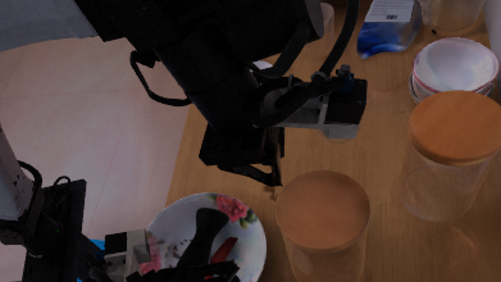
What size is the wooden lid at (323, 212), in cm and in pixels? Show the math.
Physical span ≈ 10.1 cm
Edge pixels: (275, 212), (370, 212)
Apparent span = 370 - 275 = 95 px
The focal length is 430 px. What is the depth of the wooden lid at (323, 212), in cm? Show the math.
Distance from the camera = focal length · physical span / apparent span = 430 · 10.1 / 95 = 45.7 cm
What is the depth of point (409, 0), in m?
0.771
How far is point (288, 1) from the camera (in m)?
0.283
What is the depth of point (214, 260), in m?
0.627
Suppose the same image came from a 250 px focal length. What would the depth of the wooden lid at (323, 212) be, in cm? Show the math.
Distance from the camera = focal length · physical span / apparent span = 250 · 10.1 / 95 = 26.6 cm
